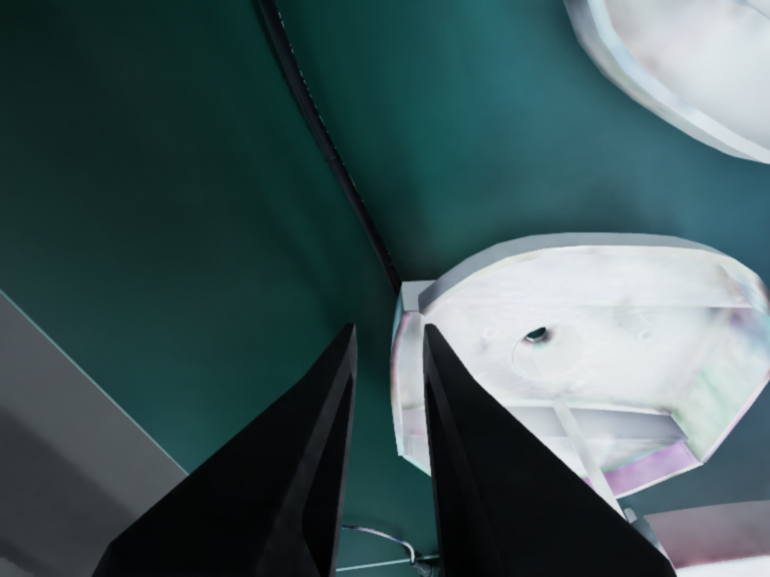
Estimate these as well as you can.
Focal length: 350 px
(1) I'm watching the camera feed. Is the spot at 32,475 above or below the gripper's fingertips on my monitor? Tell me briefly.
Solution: The spot at 32,475 appears below the gripper's fingertips in the image.
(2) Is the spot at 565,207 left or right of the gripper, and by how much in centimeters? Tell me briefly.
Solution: Close to 5.6 cm right.
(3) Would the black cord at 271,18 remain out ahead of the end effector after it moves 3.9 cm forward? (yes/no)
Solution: No
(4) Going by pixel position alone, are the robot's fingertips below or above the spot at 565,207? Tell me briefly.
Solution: The robot's fingertips appear below the spot at 565,207 in the 2D image.
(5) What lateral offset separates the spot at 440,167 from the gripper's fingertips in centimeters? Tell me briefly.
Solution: About 1.5 cm right.
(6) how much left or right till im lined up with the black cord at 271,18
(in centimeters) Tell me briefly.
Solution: Should be 3.0 cm left.
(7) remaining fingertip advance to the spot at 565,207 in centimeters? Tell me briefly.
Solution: Around 2.7 cm forward.
